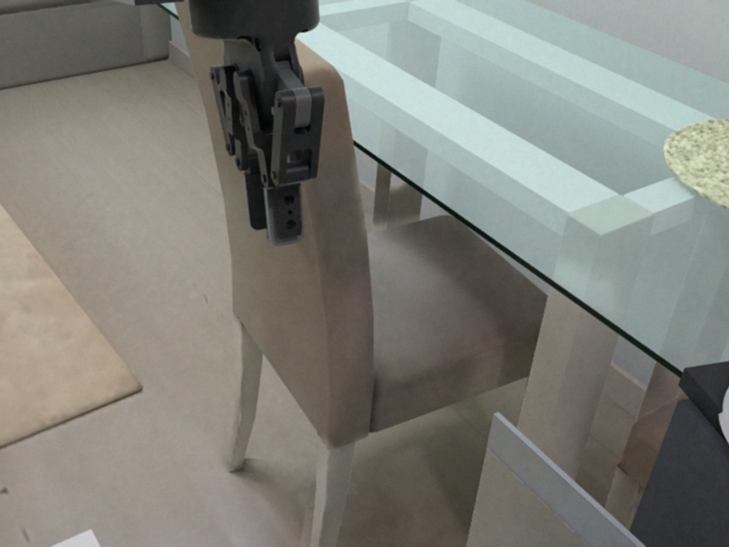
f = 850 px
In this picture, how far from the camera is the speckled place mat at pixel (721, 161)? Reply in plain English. Its depth is about 1.23 meters.
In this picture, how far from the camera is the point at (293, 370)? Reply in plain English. Its depth is about 1.31 meters.
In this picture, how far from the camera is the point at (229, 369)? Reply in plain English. Its depth is about 1.94 meters.
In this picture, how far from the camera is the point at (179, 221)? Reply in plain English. Its depth is about 2.44 meters.
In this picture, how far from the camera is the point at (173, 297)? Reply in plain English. Its depth is about 2.15 meters.
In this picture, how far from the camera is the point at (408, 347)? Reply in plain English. Its depth is about 1.30 meters.
